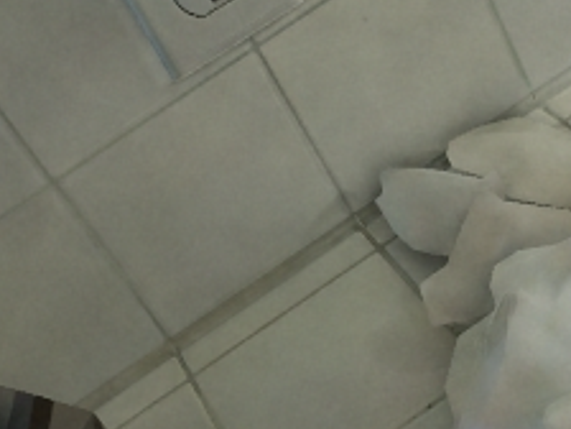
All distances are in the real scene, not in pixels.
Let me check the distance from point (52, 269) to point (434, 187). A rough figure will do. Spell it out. eighteen centimetres
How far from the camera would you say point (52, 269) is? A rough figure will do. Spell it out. sixty-six centimetres
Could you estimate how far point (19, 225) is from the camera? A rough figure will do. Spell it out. sixty-five centimetres
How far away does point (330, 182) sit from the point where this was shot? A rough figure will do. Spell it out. seventy centimetres
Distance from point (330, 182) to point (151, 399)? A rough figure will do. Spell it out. fourteen centimetres
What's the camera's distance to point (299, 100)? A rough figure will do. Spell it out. sixty-seven centimetres
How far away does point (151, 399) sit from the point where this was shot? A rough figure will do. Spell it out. sixty-nine centimetres
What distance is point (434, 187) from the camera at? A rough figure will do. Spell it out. sixty-six centimetres
